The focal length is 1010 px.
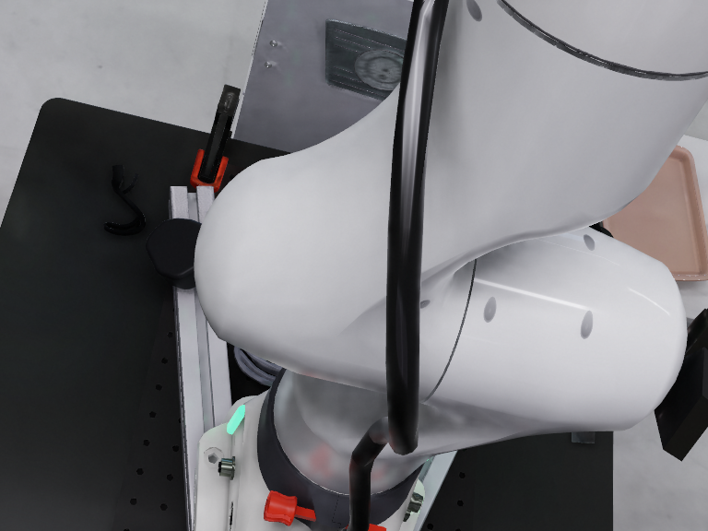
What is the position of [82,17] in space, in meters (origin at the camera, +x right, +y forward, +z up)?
(-0.510, 1.879, 0.465)

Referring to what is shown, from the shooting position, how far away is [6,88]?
5.815 feet

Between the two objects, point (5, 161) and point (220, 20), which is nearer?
point (5, 161)

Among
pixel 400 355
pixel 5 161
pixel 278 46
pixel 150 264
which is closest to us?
pixel 400 355

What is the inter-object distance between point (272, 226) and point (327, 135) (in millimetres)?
650

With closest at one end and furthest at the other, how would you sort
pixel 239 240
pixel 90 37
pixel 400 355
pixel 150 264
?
pixel 400 355, pixel 239 240, pixel 150 264, pixel 90 37

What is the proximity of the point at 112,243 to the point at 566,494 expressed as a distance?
47.4 centimetres

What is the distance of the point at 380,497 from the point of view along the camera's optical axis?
0.674 metres

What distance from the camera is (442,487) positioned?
0.886 meters

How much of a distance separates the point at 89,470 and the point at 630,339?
509 millimetres

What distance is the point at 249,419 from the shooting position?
2.390ft

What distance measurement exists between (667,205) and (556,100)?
1.094 metres

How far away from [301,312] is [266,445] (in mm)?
241

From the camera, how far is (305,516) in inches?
26.26

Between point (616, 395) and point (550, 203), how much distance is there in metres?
0.140

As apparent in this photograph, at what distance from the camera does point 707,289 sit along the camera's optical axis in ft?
4.544

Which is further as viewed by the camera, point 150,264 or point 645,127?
point 150,264

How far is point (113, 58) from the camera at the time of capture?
1855 mm

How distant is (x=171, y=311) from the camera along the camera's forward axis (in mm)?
899

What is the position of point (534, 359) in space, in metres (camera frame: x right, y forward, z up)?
(0.085, 0.482, -0.045)

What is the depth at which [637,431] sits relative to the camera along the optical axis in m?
1.771

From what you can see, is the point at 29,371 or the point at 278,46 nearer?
the point at 29,371

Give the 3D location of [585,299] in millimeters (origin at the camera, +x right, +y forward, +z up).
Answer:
(110, 484, -16)
